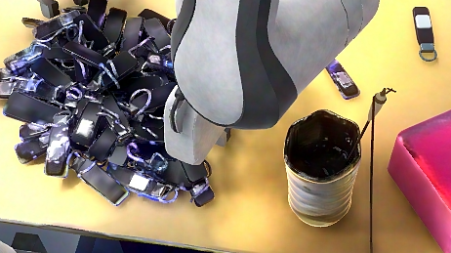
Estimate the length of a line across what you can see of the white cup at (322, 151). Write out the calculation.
Actual span ~ 11.2 cm
Endpoints: (322, 109), (322, 226)
Span in pixels = 226 - 109 = 117 px
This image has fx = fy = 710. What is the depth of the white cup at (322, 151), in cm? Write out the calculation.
Depth = focal length * actual span / span in pixels = 710 * 11.2 / 117 = 68.0 cm
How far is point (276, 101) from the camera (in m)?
0.49
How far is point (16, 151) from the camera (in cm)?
74.6
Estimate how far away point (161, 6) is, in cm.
87.7
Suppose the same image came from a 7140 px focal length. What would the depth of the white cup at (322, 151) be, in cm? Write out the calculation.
Depth = focal length * actual span / span in pixels = 7140 * 11.2 / 117 = 683.5 cm
